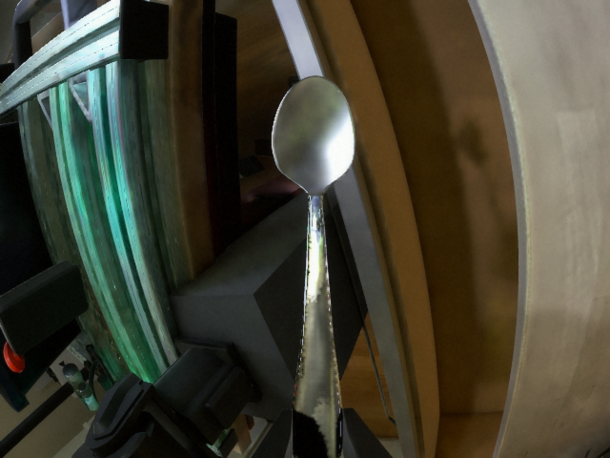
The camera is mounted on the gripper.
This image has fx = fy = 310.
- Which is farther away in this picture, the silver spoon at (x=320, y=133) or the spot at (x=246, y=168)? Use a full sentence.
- Of the silver spoon at (x=320, y=133) and the spot at (x=246, y=168), the more remote from the camera is the spot at (x=246, y=168).
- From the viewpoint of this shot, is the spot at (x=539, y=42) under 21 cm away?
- Yes
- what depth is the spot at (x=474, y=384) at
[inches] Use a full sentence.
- Measured from the camera, the spot at (x=474, y=384) is 17.1 in away.
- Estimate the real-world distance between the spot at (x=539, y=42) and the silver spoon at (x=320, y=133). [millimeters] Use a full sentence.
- A string stretched from the spot at (x=539, y=42) to the silver spoon at (x=320, y=133) would measure 113 mm.
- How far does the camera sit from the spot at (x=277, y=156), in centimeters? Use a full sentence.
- The distance between the lens and the spot at (x=277, y=156) is 13.2 cm.
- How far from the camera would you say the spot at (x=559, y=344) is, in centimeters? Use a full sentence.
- The spot at (x=559, y=344) has a depth from the camera of 13.3 cm.
